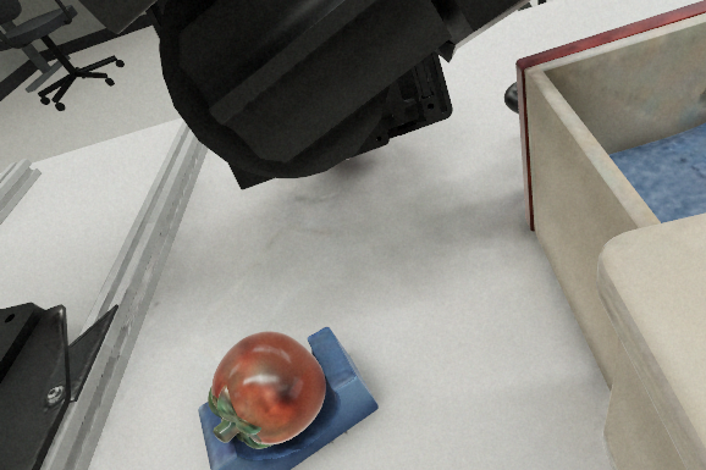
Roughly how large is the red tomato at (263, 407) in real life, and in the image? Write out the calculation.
True size ≈ 4.1 cm
Edge pixels: (256, 449), (278, 332)
Apparent size = √((278 - 256)² + (449 - 332)²) = 119 px
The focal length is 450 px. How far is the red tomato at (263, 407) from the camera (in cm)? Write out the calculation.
Depth = focal length · true size / apparent size = 450 · 4.1 / 119 = 15.5 cm
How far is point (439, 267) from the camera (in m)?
0.23
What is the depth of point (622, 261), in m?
0.08
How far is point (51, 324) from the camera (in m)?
0.25
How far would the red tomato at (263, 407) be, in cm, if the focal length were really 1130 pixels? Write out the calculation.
Depth = focal length · true size / apparent size = 1130 · 4.1 / 119 = 38.9 cm
